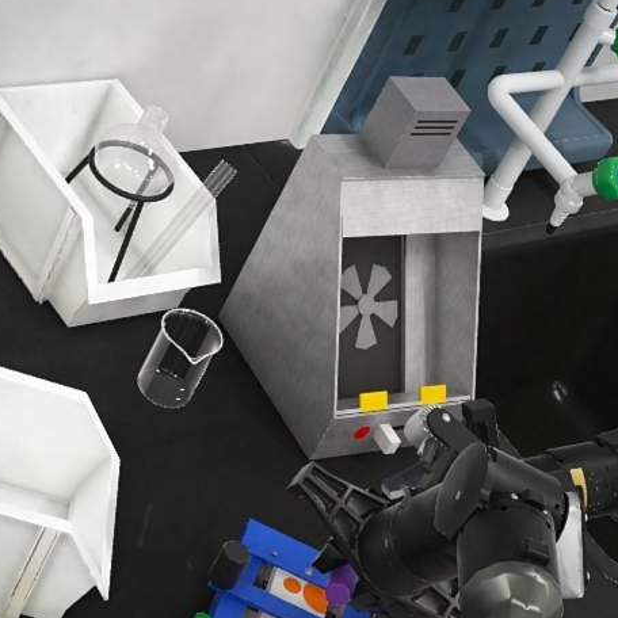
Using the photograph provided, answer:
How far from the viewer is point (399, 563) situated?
1.217m

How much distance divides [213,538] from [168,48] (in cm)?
51.5

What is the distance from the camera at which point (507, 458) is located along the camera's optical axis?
3.727 ft

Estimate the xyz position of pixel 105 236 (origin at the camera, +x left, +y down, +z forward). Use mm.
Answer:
(193, -68, 1830)

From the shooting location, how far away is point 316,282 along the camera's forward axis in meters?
1.693

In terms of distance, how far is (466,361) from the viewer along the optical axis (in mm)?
1787

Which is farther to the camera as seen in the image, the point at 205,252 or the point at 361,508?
the point at 205,252

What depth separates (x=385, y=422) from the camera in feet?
5.689

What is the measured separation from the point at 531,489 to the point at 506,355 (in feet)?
3.866

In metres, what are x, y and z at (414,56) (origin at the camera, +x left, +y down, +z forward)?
(-0.113, -0.271, 2.079)

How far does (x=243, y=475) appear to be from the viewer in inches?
65.69

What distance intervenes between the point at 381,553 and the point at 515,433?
112.5 cm

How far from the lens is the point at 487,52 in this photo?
2163mm

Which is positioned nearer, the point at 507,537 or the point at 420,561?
the point at 507,537

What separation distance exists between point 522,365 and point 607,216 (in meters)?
0.214

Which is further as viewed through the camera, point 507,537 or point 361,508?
point 361,508

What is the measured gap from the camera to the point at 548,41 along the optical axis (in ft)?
7.304

